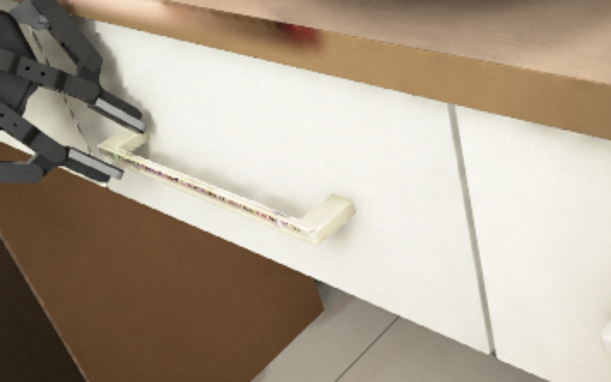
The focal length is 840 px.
straight-line distance the spot at pixel (100, 304) to the spot at pixel (415, 136) (cm):
90
the spot at pixel (237, 185)-the spot at pixel (79, 331) closer to camera:
spot at pixel (237, 185)
the spot at pixel (586, 374) range from camera (cm):
42
depth of the spot at pixel (415, 136) (cm):
41
farther-by the spot at pixel (474, 374) vs the spot at pixel (394, 271) (cm):
85
distance camera to the spot at pixel (100, 304) (cm):
122
d(the spot at pixel (394, 271), the spot at pixel (237, 185)) (cm):
13
